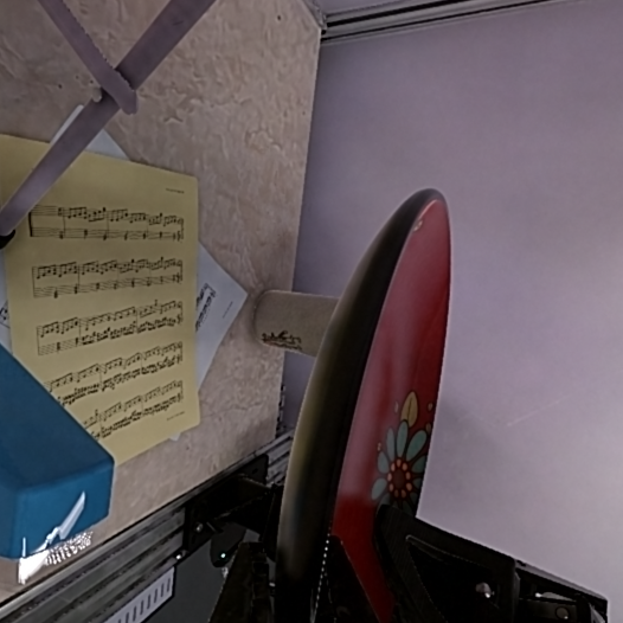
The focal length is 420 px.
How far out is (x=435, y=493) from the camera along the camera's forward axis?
713 mm

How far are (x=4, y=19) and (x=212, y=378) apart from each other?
40.5 cm

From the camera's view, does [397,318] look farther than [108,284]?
No

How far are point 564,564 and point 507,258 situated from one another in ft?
1.52

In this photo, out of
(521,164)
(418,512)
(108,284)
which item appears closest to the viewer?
(108,284)

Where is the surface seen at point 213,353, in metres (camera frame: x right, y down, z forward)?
(-0.128, 0.055, 0.535)

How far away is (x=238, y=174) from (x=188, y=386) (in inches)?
10.94

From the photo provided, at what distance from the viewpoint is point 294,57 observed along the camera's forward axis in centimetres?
62.6

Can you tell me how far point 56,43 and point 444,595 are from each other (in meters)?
0.43

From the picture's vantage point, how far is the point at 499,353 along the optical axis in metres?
0.67

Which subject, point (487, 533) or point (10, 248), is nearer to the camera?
point (10, 248)

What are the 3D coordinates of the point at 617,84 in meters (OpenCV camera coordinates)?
(0.418, -0.311, 0.599)

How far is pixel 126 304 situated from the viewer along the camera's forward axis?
398 mm

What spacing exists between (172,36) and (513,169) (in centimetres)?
60.5

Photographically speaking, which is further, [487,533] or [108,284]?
[487,533]

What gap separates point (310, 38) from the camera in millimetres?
664

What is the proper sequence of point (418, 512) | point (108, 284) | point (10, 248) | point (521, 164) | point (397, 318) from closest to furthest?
point (397, 318) → point (10, 248) → point (108, 284) → point (521, 164) → point (418, 512)

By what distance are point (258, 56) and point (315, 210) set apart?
0.29m

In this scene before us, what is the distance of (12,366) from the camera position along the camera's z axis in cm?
20.6

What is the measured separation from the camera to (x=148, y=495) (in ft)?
1.53

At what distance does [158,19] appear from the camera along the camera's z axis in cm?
17.8

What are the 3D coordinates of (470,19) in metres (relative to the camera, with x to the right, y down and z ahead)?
(0.247, -0.457, 0.671)

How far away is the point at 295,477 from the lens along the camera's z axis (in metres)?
0.07
